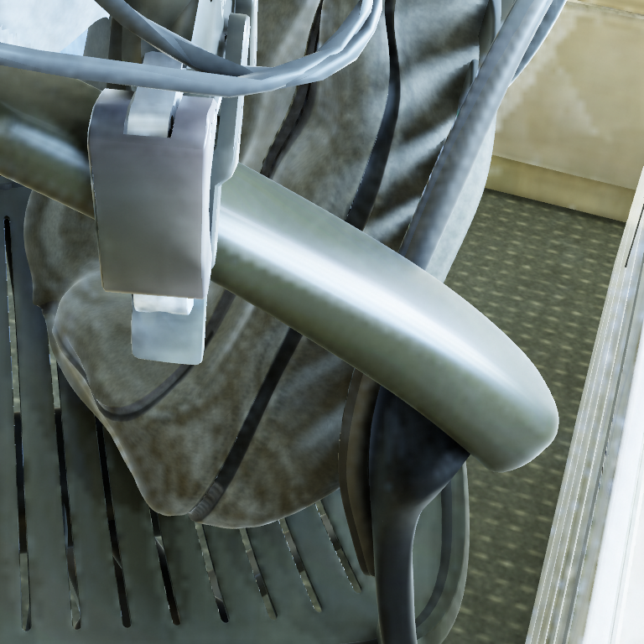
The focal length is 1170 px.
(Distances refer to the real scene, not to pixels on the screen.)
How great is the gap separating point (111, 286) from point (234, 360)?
24.8 centimetres

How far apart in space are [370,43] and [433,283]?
0.533ft

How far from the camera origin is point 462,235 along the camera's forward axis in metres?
0.56

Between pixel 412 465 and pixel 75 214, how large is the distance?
15.88 inches

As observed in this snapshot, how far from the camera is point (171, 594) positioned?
2.380ft

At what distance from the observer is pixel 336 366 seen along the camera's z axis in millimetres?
560

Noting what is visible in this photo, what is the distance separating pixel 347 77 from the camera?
53.0 centimetres

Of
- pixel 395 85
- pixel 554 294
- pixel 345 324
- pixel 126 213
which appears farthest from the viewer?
pixel 554 294

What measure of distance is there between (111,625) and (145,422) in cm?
11.9

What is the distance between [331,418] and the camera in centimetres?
56.6

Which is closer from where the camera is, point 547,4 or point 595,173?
point 547,4

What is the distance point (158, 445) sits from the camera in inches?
22.53

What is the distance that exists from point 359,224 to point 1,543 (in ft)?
0.96

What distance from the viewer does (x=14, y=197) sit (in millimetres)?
886

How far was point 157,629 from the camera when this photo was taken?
1.997 feet

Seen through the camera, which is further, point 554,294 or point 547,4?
point 554,294

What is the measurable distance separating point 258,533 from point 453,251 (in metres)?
0.23

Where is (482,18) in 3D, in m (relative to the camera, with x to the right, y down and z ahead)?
(0.076, -0.144, 0.555)

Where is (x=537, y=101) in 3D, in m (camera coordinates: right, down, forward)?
(0.301, -0.309, 1.641)

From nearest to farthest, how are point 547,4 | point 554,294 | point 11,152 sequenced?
point 11,152
point 547,4
point 554,294

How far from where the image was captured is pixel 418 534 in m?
0.67

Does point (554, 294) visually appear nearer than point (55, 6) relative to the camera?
No

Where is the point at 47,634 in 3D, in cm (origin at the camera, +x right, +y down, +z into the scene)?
(-14.1, 16.0, 60.1)
